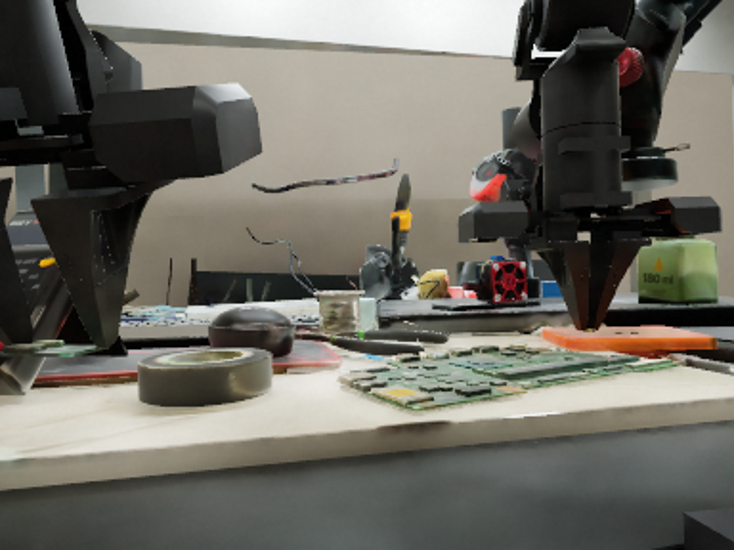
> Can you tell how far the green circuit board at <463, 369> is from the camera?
~315 millimeters.
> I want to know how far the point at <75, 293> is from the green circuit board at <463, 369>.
~208 millimeters.
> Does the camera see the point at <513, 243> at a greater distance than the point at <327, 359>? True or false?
True.
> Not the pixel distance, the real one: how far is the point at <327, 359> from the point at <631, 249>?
~241 millimeters.
